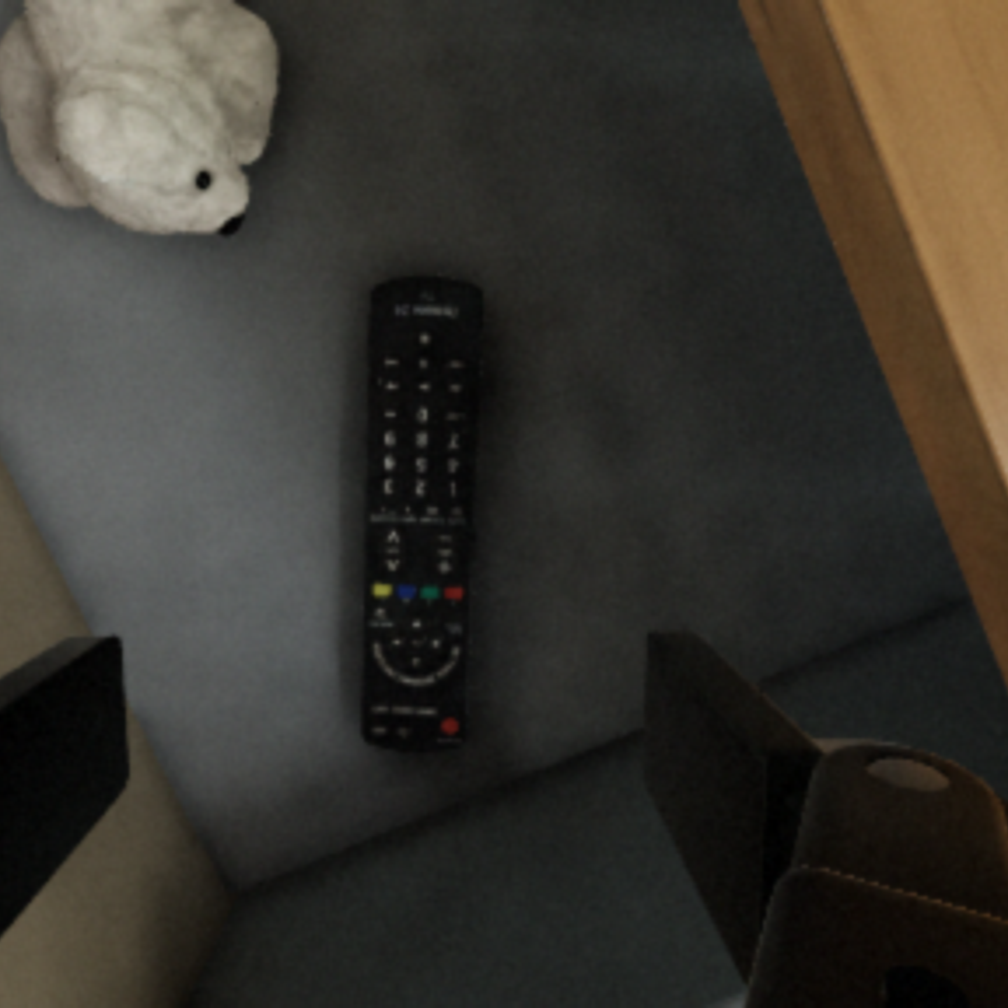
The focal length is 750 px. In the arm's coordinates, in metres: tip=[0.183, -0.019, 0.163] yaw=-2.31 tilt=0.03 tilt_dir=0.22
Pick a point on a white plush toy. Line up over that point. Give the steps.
White plush toy: at (131, 78)
Where the gripper would land: (444, 502)
Offset right in the picture ~ -0.111 m
Offset up in the picture ~ 0.160 m
Picture right, in the arm's axes = (cos(yaw), sin(yaw)) = (cos(-2.31), sin(-2.31)) = (-0.674, -0.739)
Picture up, in the arm's axes = (-sin(yaw), cos(yaw)) = (0.739, -0.674)
Move = offset right * picture right + offset up * picture up = -0.111 * (-0.674, -0.739) + 0.160 * (0.739, -0.674) = (0.193, -0.026) m
New position = tip + move = (0.183, -0.019) + (0.193, -0.026) = (0.376, -0.045) m
Distance to move = sqrt(0.193**2 + (-0.026)**2) = 0.195 m
Lined up already (within 0.02 m)? 0.195 >= 0.02, so no
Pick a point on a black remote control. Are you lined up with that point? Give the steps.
Black remote control: at (425, 673)
Where the gripper would land: (444, 502)
Offset right in the picture ~ -0.009 m
Offset up in the picture ~ -0.078 m
Picture right, in the arm's axes = (cos(yaw), sin(yaw)) = (cos(-2.31), sin(-2.31)) = (-0.674, -0.739)
Picture up, in the arm's axes = (-sin(yaw), cos(yaw)) = (0.739, -0.674)
Move = offset right * picture right + offset up * picture up = -0.009 * (-0.674, -0.739) + (-0.078) * (0.739, -0.674) = (-0.052, 0.059) m
New position = tip + move = (0.183, -0.019) + (-0.052, 0.059) = (0.131, 0.040) m
Distance to move = sqrt((-0.052)**2 + 0.059**2) = 0.079 m
Lined up (within 0.02 m)? 0.079 >= 0.02, so no
